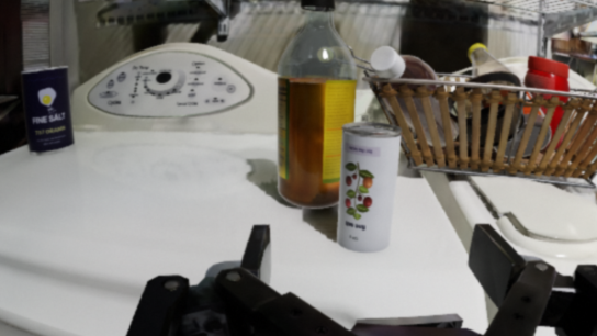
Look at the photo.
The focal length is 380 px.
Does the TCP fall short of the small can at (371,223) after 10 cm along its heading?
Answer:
no
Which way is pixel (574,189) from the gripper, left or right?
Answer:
right
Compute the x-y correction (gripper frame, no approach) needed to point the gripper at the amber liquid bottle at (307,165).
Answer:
3.1 cm to the left / 1.3 cm down
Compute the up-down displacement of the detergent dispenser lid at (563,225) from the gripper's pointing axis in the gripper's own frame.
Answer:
4.7 cm down
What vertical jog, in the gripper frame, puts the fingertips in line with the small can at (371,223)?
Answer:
3.3 cm down
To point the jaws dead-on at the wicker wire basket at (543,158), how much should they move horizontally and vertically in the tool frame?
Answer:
22.4 cm to the right / 1.5 cm down
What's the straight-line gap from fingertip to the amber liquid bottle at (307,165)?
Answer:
roughly 16.0 cm
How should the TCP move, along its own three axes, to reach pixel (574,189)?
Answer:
28.6 cm to the right / 5.5 cm down / 20.3 cm forward
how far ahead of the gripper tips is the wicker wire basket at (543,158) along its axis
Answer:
roughly 19.4 cm
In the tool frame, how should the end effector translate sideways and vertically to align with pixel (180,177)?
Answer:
17.8 cm to the left / 5.1 cm down
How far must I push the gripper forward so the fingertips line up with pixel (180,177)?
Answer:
roughly 24.4 cm
